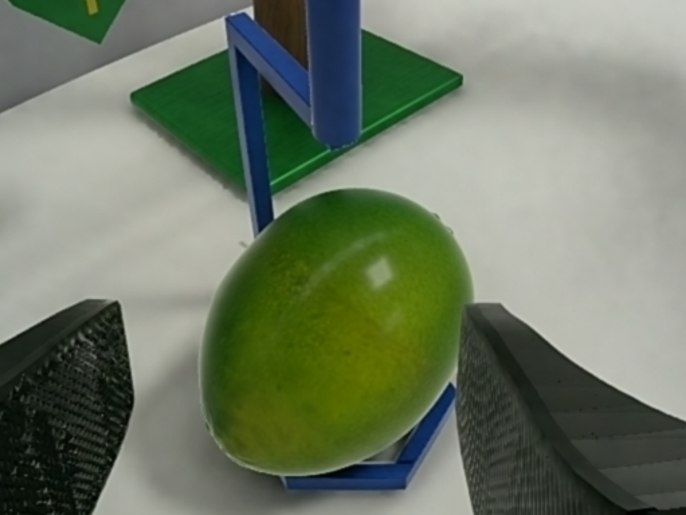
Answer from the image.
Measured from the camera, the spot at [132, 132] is 32 centimetres away.
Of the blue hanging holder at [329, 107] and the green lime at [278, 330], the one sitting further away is the green lime.
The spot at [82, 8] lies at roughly 20 centimetres from the camera.
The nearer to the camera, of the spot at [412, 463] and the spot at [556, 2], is the spot at [412, 463].
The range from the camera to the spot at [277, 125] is 31 centimetres.
